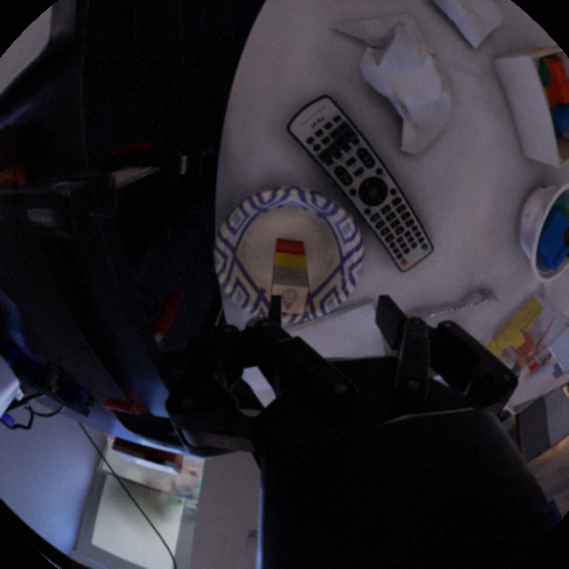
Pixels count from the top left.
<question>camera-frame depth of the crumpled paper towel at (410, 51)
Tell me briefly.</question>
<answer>Looks like 11.7 cm.</answer>
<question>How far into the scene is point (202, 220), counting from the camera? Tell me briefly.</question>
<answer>102.4 cm, roughly.</answer>
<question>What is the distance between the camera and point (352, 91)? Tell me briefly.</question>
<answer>The camera is 17.9 cm from point (352, 91).</answer>
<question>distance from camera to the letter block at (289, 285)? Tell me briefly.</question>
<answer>Estimated at 19.5 cm.</answer>
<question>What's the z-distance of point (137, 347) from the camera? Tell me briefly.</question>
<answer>15.8 cm, roughly.</answer>
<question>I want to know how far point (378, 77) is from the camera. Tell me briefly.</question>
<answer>Its depth is about 14.2 cm.</answer>
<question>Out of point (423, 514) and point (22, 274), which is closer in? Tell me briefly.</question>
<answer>Point (423, 514), by the look of it.</answer>
